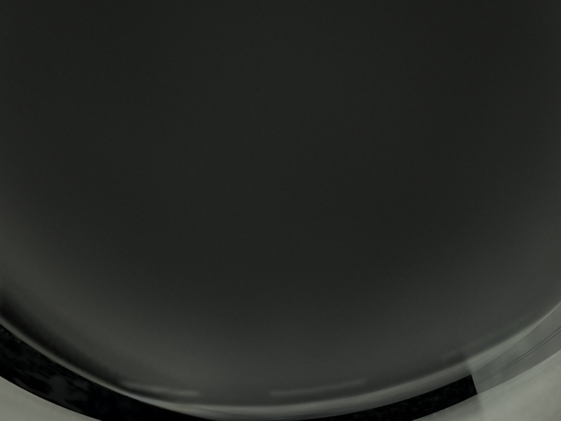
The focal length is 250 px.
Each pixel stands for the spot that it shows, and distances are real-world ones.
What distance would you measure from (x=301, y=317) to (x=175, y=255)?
3.35 inches

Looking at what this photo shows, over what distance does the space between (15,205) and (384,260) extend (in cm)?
19.6

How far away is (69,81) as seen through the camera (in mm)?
53

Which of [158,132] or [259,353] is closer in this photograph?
[158,132]

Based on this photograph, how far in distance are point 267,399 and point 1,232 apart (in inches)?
18.27

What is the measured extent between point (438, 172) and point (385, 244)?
40mm

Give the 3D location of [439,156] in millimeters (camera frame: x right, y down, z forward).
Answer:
(58, -20, 78)

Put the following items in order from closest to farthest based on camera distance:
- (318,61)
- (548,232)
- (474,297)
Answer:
(318,61) < (548,232) < (474,297)

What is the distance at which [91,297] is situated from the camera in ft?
0.434

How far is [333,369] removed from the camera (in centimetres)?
24.1

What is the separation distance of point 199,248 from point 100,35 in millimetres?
88

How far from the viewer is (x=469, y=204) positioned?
9.4 centimetres

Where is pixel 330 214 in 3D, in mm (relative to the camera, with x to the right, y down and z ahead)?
(19, 1, 93)

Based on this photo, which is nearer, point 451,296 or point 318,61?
point 318,61

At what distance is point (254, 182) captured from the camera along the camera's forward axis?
0.272 ft

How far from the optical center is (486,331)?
10.13 inches

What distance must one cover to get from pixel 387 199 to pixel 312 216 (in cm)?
3.0

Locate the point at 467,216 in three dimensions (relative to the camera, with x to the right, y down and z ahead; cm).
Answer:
(9.0, 0.3, 9.8)

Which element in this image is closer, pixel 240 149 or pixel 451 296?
pixel 240 149

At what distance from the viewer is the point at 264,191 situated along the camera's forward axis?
0.280ft

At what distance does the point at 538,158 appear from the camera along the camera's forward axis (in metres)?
0.077

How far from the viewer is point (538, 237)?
119 mm

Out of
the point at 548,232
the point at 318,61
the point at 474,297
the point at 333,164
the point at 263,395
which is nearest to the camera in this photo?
the point at 318,61
